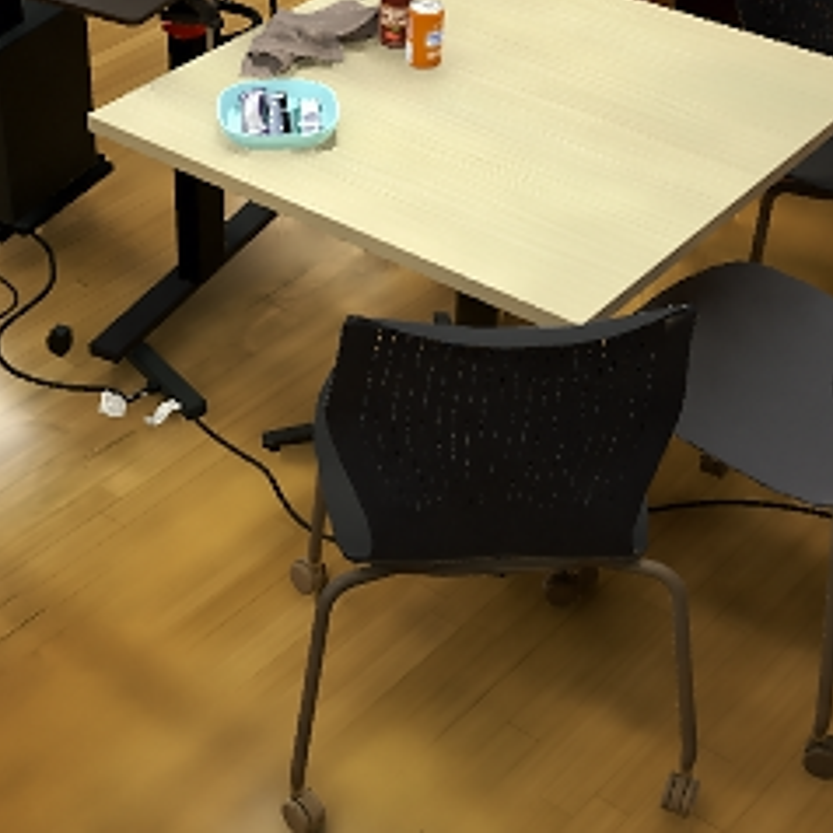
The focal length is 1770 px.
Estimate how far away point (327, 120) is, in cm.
273.5
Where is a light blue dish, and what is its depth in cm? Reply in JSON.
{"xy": [295, 92], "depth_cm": 279.4}
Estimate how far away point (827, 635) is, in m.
2.434
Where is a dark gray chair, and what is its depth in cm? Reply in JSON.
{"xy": [439, 488], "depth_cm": 225.5}
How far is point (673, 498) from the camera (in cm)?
305.0
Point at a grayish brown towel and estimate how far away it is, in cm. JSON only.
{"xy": [281, 40], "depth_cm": 290.5}
